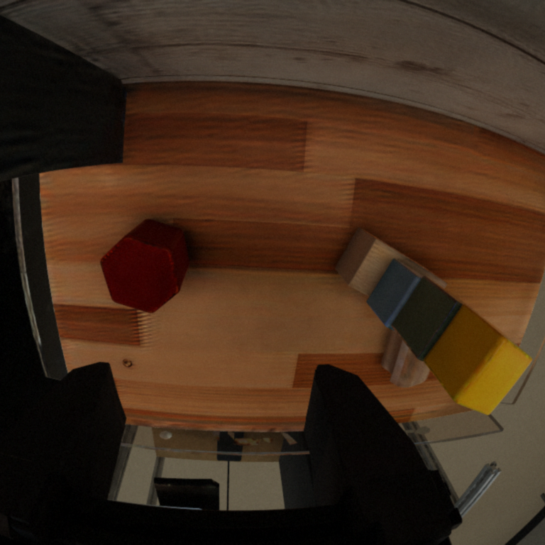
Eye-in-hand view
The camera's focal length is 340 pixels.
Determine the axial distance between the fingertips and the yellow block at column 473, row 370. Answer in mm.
about 5 mm

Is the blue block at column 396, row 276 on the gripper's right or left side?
right

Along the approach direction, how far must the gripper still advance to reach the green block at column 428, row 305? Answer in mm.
about 46 mm

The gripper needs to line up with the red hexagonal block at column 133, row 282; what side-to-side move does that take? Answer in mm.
left: 44 mm

